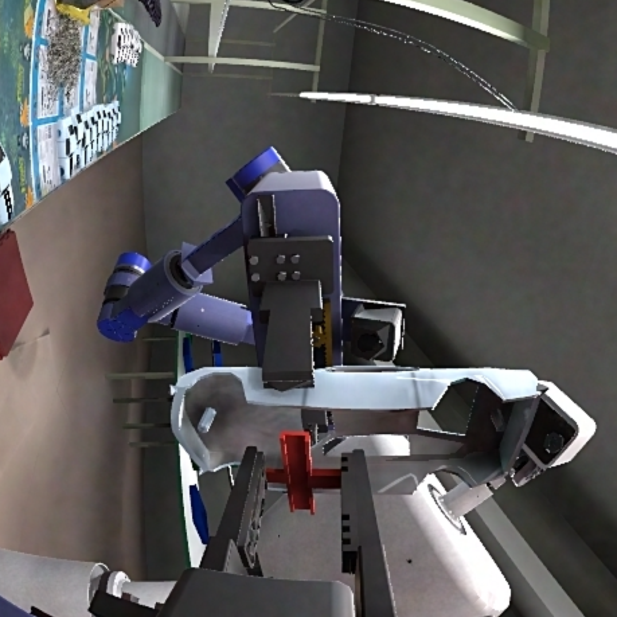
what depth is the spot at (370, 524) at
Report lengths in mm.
89 millimetres
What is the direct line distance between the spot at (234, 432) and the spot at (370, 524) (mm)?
75 millimetres
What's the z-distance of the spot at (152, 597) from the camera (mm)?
413 millimetres
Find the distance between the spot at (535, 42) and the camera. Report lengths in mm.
592 millimetres
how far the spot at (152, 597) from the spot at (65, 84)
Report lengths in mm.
925 millimetres
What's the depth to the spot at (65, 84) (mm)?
548 millimetres
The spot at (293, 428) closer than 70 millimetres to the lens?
No
